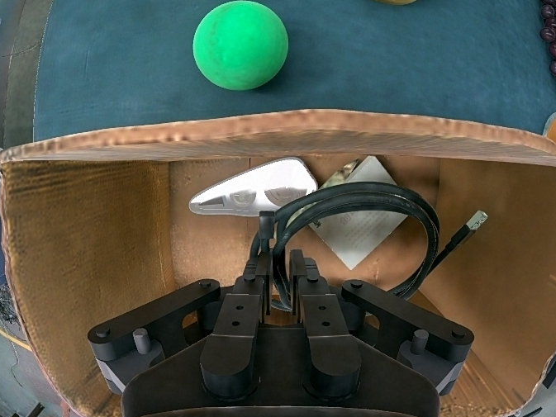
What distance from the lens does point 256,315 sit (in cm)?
8.1

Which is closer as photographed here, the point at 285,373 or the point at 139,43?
the point at 285,373

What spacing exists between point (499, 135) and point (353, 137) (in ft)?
0.13

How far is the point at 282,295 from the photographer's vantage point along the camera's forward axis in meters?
0.17

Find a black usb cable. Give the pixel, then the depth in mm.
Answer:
(349, 191), 133 mm

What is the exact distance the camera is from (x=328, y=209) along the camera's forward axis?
0.446 ft

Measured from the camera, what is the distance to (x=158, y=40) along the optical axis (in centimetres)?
19.1

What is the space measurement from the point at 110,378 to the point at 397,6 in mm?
302

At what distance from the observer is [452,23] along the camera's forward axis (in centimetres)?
18.2

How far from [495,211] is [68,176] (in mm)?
225

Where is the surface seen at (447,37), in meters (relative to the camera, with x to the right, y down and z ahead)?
(0.151, -0.155, 0.185)

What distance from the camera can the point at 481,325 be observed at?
136 mm

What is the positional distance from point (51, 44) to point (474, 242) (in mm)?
416

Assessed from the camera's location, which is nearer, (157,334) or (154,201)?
(157,334)

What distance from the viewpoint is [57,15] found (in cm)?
17.8

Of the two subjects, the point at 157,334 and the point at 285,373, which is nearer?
the point at 285,373

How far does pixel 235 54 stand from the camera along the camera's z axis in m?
0.14

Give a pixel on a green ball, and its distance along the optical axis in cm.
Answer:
(242, 45), 13.8 cm

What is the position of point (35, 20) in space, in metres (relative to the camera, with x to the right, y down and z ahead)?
(-1.232, -0.951, 0.792)
